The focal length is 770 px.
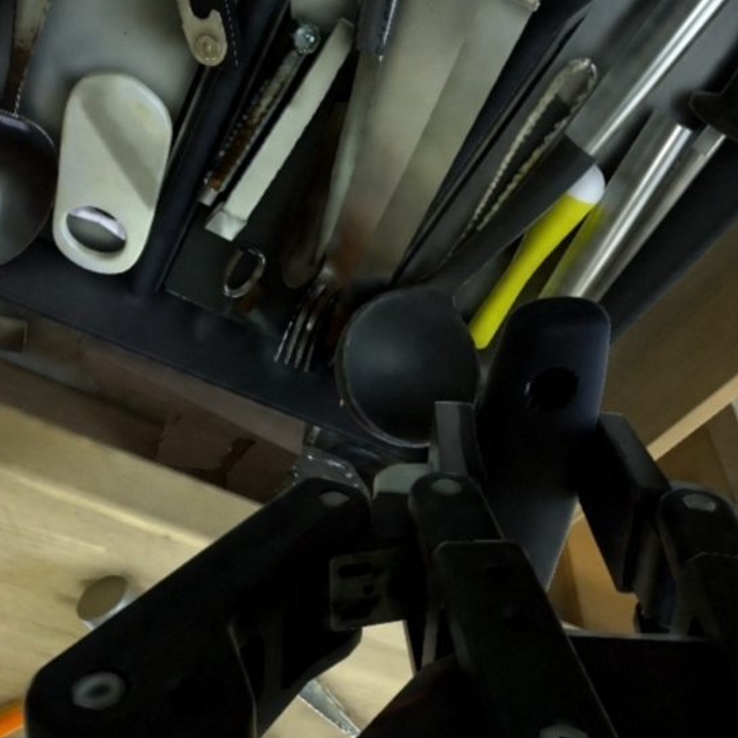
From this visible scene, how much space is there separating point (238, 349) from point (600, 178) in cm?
21.1

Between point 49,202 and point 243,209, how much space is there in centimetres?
9.7

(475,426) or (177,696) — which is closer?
(177,696)

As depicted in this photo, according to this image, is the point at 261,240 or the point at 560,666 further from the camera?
the point at 261,240

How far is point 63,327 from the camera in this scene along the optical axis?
461 mm

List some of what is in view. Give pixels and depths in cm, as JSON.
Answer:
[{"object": "black handled knife", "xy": [440, 10], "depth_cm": 31.5}, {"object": "long narrow utensil", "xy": [558, 113], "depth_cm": 35.2}, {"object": "black ladle", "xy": [399, 330], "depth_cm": 42.5}]

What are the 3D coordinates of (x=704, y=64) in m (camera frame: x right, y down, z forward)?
(0.147, -0.133, 0.338)

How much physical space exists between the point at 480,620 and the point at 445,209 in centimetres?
32.2

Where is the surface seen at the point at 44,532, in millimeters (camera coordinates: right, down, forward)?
(-115, 58, 276)

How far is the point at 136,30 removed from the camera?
1.108 ft

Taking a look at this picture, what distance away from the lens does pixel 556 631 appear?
0.281ft

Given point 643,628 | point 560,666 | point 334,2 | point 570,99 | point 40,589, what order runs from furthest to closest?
point 570,99
point 334,2
point 40,589
point 643,628
point 560,666

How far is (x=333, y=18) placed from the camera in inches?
12.87

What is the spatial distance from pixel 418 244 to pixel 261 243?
81 millimetres

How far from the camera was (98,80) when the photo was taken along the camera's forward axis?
0.346 meters

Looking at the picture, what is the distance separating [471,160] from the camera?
36.8cm

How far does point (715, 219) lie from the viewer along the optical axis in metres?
0.352

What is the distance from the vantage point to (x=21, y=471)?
0.844ft
